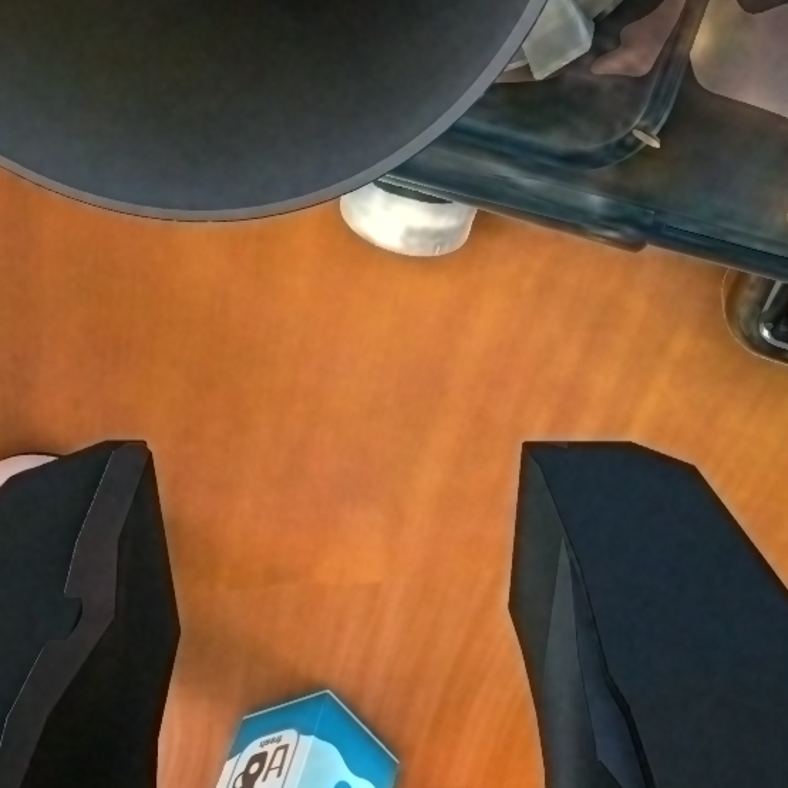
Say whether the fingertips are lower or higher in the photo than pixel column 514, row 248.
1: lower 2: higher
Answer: 1
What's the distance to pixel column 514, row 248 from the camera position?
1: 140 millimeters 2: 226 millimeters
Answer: 2
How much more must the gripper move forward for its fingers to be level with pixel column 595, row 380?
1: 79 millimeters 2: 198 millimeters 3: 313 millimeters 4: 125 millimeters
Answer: 4
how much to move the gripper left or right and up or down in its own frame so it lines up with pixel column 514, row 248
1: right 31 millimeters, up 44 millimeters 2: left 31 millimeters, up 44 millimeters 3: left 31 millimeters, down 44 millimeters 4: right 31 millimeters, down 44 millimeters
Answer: 4
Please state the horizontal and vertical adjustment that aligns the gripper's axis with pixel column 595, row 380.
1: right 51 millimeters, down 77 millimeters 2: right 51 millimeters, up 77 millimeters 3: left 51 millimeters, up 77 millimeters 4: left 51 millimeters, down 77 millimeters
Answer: 1
